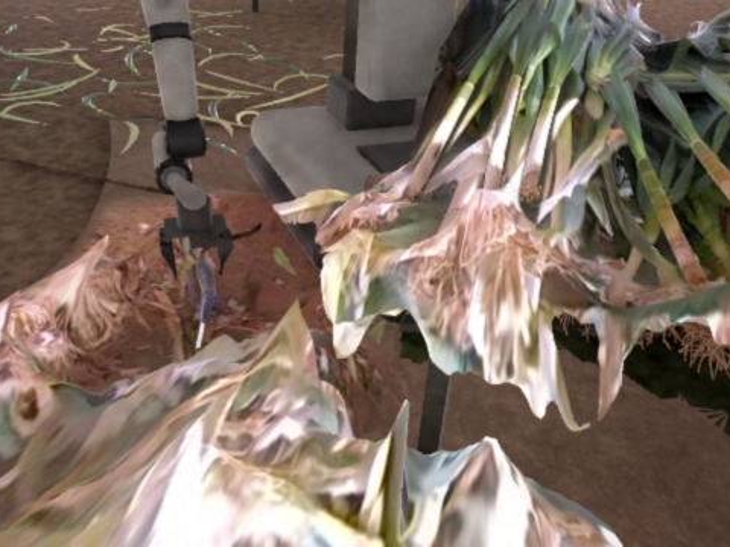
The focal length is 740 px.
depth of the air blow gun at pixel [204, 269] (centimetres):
134
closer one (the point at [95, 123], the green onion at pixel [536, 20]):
green onion at pixel [536, 20]
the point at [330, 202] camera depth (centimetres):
98
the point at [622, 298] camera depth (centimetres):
83
